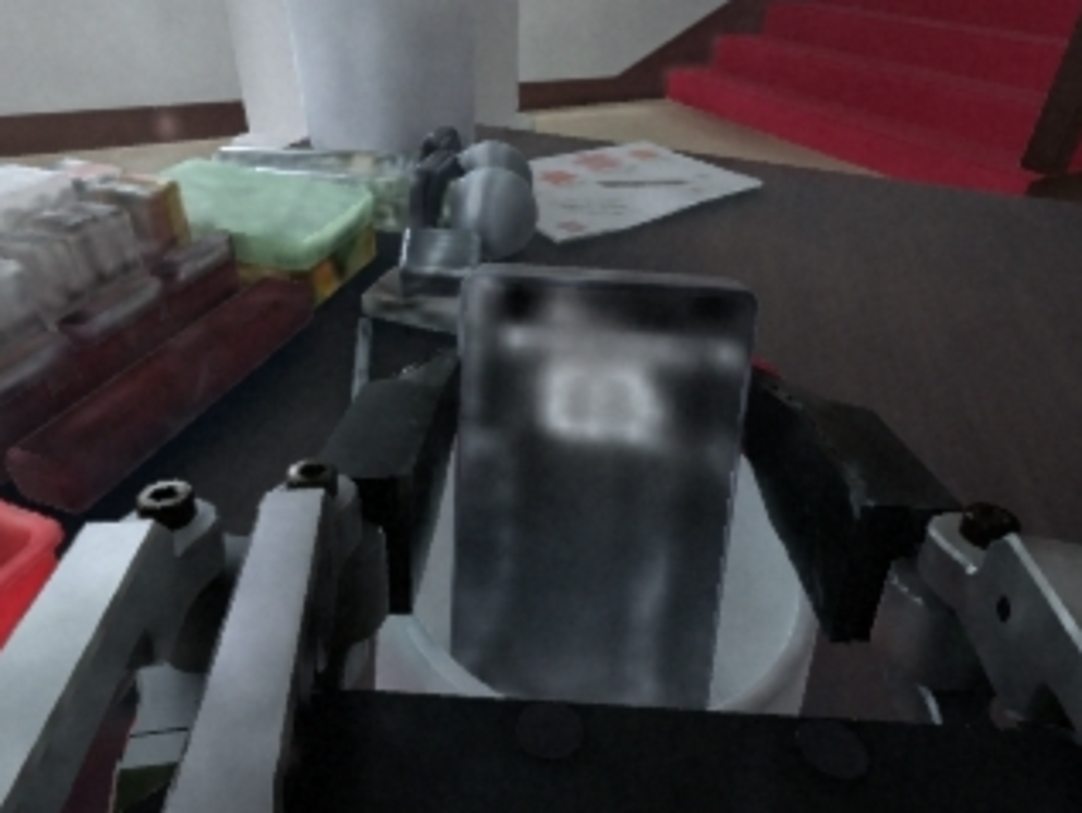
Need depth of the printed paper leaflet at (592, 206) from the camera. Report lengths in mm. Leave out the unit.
509

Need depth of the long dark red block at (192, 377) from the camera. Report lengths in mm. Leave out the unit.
284

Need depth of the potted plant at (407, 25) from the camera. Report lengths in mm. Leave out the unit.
512

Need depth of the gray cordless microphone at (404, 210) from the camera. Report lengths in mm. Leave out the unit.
420

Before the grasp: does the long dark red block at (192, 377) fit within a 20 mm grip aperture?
No

